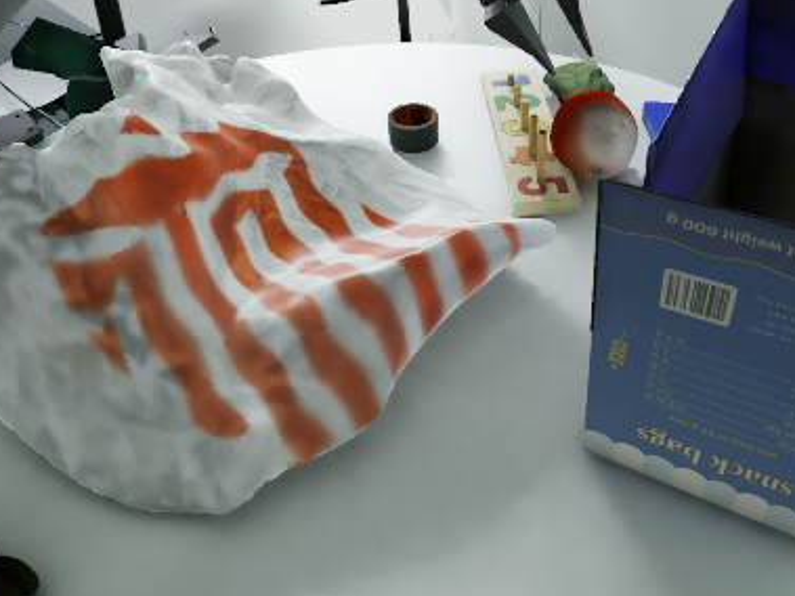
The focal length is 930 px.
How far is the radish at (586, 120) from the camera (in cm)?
78.3
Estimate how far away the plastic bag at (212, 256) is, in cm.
57.9
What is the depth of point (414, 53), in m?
0.98
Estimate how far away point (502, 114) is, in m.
0.85
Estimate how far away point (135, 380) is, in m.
0.54
